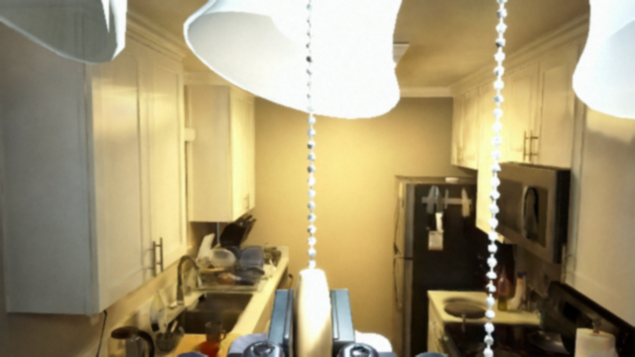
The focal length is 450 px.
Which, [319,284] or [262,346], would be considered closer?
[262,346]

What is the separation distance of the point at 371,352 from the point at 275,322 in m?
0.036

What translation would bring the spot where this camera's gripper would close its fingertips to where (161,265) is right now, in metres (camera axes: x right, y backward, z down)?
(-0.676, -1.765, 0.324)

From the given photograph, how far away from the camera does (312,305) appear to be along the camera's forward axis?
6.04 inches

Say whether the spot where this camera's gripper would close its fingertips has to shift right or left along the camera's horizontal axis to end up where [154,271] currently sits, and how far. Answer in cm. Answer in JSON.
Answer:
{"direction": "left", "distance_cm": 68.1}

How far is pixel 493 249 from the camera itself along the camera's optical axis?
0.456 feet

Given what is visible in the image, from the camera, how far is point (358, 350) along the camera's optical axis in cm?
12.8

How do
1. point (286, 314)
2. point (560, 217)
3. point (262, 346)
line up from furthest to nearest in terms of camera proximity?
1. point (560, 217)
2. point (286, 314)
3. point (262, 346)

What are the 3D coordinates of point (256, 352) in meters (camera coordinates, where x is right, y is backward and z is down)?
(-0.017, -0.127, 0.049)

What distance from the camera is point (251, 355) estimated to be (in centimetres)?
12.6

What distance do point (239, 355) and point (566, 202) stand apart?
1.990 m

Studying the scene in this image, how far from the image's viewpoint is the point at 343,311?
0.154 m

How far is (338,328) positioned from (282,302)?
26 millimetres

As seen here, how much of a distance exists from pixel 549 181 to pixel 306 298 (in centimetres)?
196.9

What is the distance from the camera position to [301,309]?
15.4 cm

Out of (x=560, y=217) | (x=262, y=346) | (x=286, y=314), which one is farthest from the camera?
(x=560, y=217)

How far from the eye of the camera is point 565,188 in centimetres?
182.6

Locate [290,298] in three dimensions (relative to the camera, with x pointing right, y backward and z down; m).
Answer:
(-0.010, -0.162, 0.044)

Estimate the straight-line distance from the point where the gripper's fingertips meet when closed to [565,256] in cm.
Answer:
193.6

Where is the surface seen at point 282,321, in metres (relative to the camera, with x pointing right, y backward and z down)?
(-0.012, -0.149, 0.048)

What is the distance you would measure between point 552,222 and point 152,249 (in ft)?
5.444

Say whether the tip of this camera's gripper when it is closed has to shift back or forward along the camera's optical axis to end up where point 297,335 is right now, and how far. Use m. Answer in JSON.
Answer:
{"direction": "back", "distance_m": 0.019}

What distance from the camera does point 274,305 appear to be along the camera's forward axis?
15.9 cm

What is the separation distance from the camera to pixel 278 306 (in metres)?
0.158

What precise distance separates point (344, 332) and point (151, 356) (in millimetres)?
2029

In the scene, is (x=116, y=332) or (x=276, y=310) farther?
(x=116, y=332)
